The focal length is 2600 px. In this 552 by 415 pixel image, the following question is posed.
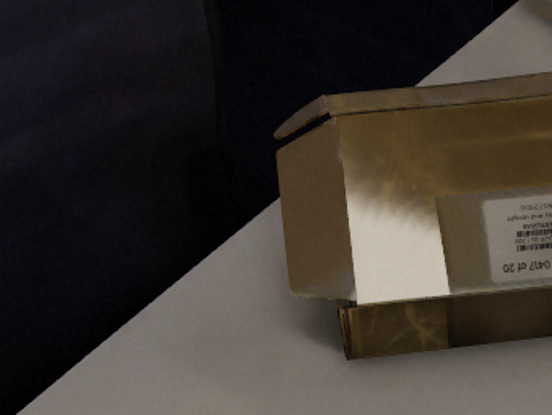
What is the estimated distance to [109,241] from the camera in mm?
1906

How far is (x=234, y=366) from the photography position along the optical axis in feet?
5.128

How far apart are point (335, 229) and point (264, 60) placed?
1.456 metres

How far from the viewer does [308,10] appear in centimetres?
303.9

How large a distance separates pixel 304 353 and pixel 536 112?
0.201m

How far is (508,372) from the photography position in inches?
60.64

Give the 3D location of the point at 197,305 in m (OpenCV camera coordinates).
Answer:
(-0.048, 0.060, 1.605)

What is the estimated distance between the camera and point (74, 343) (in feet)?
6.325

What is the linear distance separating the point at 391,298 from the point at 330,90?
1.419 meters

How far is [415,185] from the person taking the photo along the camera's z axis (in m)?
1.538

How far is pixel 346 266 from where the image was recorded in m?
1.525

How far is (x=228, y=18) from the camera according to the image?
3.040 metres

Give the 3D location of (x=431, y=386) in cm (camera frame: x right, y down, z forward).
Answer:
(9.2, 10.6, 153.7)

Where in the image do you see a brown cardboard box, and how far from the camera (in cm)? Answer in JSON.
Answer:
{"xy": [525, 191], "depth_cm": 153.7}

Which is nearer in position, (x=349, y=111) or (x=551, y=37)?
(x=349, y=111)

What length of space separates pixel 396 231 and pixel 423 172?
0.131 ft

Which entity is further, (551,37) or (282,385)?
(551,37)

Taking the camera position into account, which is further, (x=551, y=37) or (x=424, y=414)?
(x=551, y=37)
